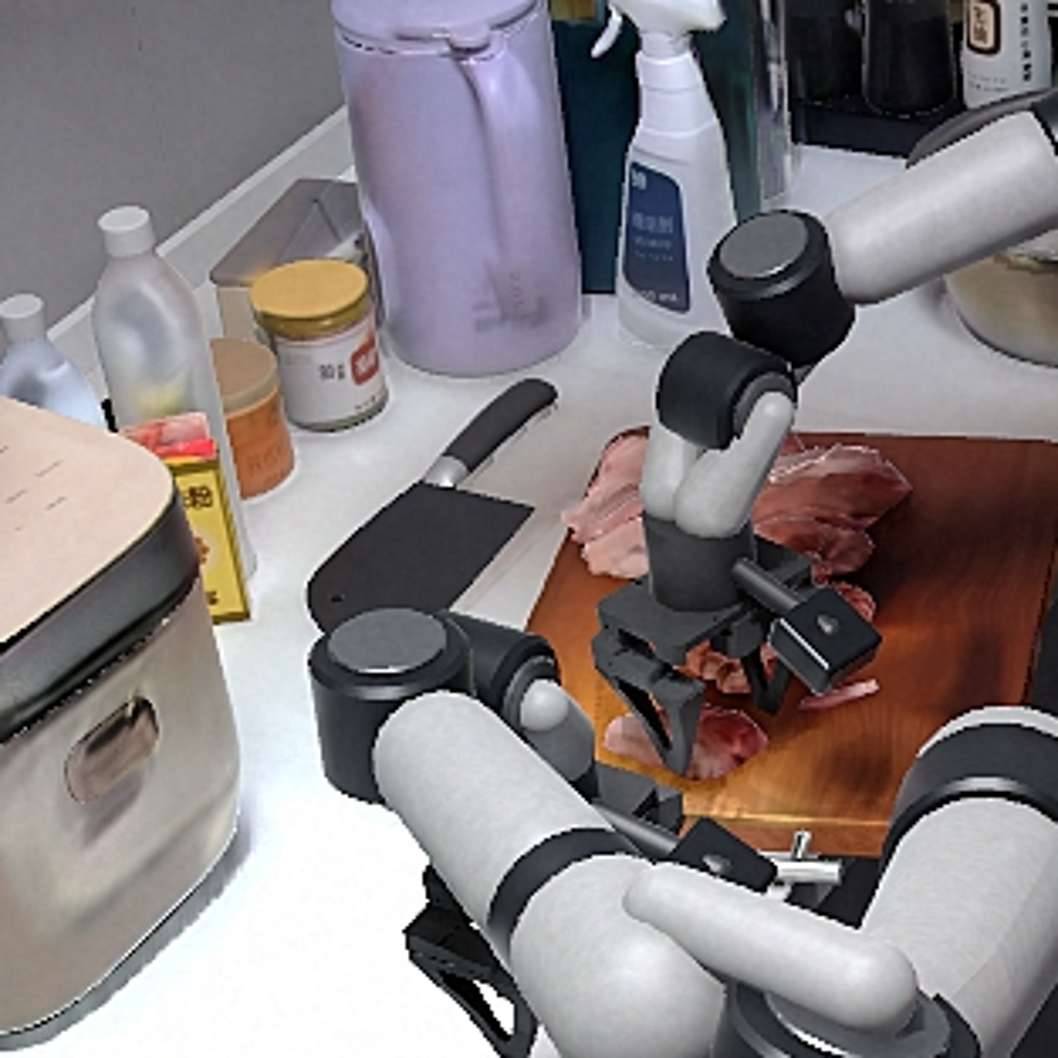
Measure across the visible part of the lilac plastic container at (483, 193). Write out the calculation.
Actual size ≈ 14.0 cm
Edge pixels: (362, 211), (570, 181)
Size in pixels = √((570 − 362)² + (211 − 181)²) = 210 px
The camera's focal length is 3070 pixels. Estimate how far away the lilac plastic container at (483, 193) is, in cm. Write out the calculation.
Distance = focal length × actual size ÷ size in pixels = 3070 × 14.0 ÷ 210 = 204.7 cm
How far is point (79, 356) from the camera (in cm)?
213.0
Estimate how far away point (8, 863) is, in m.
1.494
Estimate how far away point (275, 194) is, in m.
2.288
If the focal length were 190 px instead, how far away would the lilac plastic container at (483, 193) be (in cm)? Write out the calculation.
Distance = focal length × actual size ÷ size in pixels = 190 × 14.0 ÷ 210 = 12.7 cm
